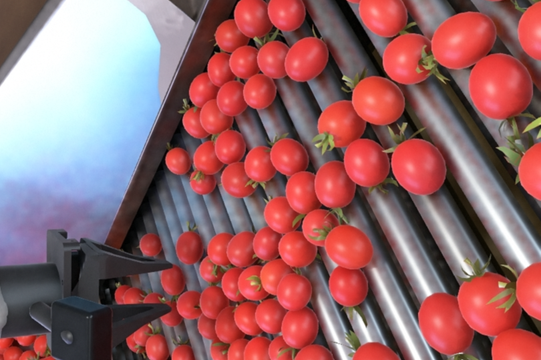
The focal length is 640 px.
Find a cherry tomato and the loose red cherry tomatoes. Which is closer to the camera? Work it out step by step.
Cherry tomato: pixel (377, 19), depth ≈ 35.7 cm
Loose red cherry tomatoes: pixel (456, 323), depth ≈ 31.5 cm
Comparison: 31.5 < 35.7
Closer: loose red cherry tomatoes
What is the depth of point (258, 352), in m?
0.487
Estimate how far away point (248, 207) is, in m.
0.524
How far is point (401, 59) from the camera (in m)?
0.333
